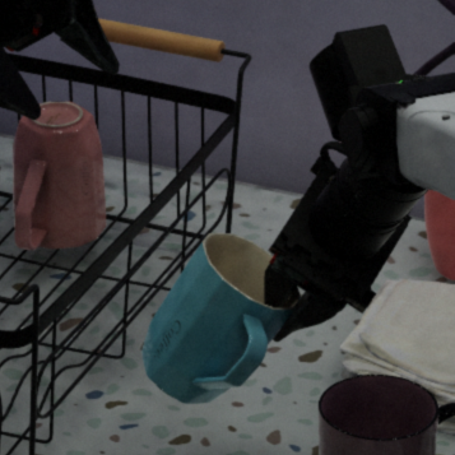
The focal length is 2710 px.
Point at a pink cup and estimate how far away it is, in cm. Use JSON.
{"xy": [66, 173], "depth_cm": 233.4}
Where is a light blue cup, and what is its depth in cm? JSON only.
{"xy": [212, 333], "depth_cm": 194.2}
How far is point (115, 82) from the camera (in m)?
2.379
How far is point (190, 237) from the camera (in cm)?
243.2
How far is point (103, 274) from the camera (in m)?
2.380
